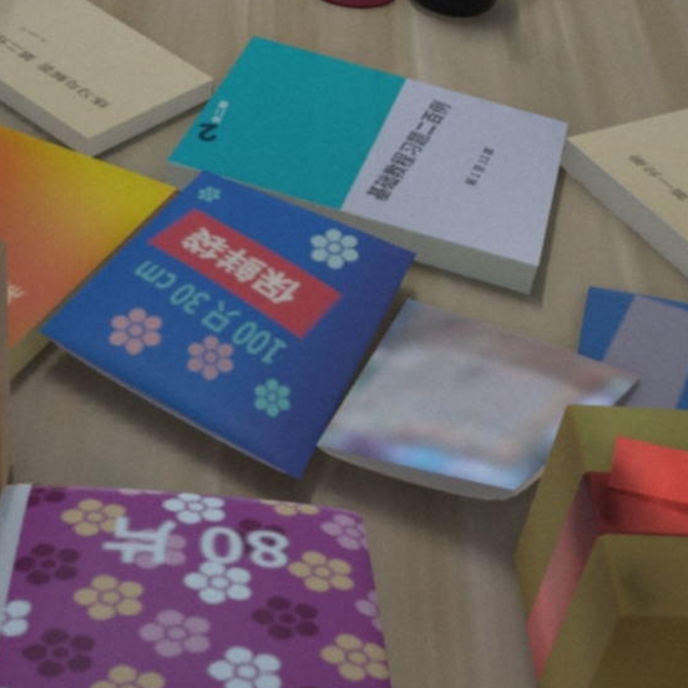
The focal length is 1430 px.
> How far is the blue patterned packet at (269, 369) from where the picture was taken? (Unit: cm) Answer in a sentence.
Looking through the camera, the blue patterned packet at (269, 369) is about 83.5 cm away.
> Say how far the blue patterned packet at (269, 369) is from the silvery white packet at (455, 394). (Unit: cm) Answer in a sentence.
The actual distance between the blue patterned packet at (269, 369) and the silvery white packet at (455, 394) is close to 11.0 cm.
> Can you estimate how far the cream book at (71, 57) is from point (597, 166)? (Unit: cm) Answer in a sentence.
The distance separating point (597, 166) and the cream book at (71, 57) is roughly 39.9 cm.
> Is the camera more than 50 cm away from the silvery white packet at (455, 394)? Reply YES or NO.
YES.
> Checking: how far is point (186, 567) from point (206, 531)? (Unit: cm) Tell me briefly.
distance from point (186, 567) to point (206, 531) is roughly 2.5 cm
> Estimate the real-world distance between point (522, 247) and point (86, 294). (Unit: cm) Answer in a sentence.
The actual distance between point (522, 247) and point (86, 294) is close to 29.6 cm.
